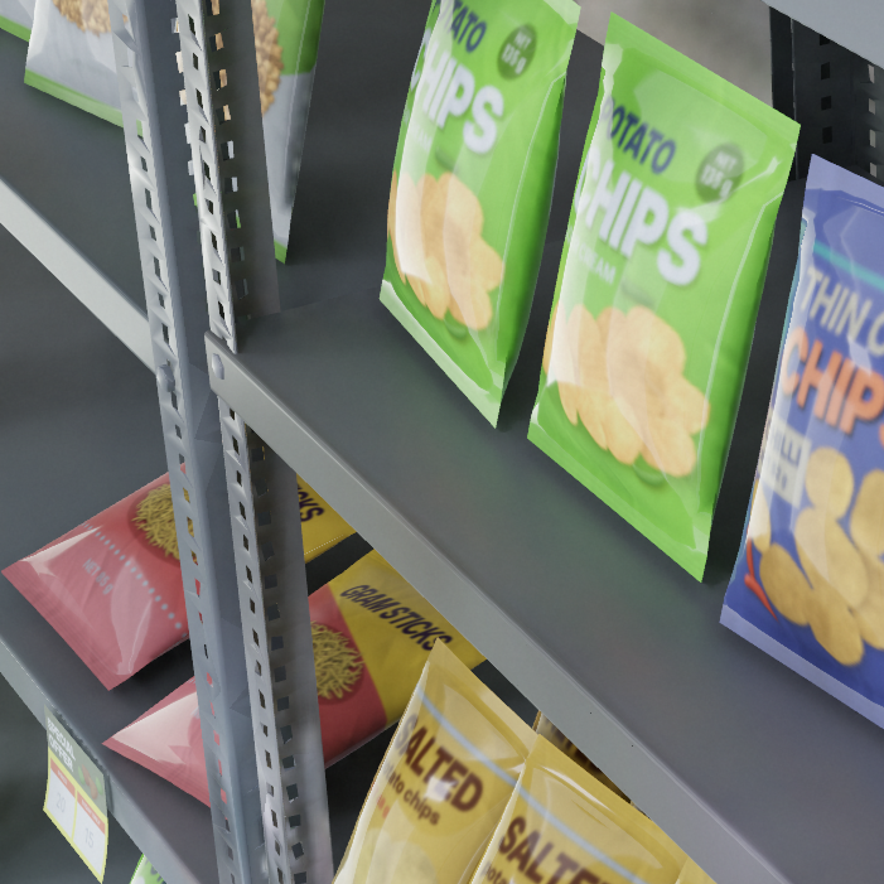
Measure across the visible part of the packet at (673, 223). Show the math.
Physical span ≈ 20.3 cm
Opposite edges: (615, 511), (705, 68)
Apparent span = √((705 − 615)² + (511 − 68)²) = 452 px
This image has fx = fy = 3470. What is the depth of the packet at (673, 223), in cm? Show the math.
Depth = focal length × physical span / apparent span = 3470 × 20.3 / 452 = 155.8 cm
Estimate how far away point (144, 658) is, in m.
2.174
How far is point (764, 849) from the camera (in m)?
1.310
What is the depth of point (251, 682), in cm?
182.0
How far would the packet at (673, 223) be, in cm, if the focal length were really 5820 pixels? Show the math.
Depth = focal length × physical span / apparent span = 5820 × 20.3 / 452 = 261.4 cm
